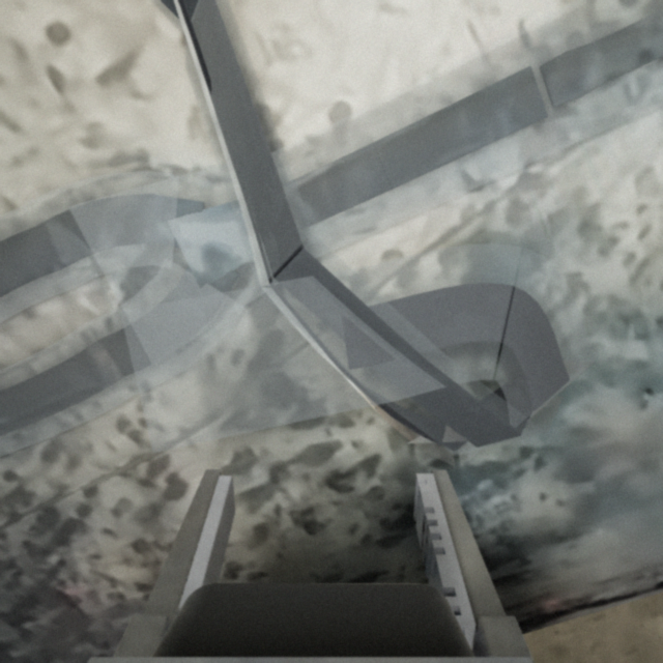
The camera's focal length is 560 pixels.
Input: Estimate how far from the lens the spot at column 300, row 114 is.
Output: 0.282 meters
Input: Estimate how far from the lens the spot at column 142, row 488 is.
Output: 0.356 meters
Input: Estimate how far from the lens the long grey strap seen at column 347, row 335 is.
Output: 0.231 meters
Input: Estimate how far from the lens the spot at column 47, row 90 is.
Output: 0.288 meters
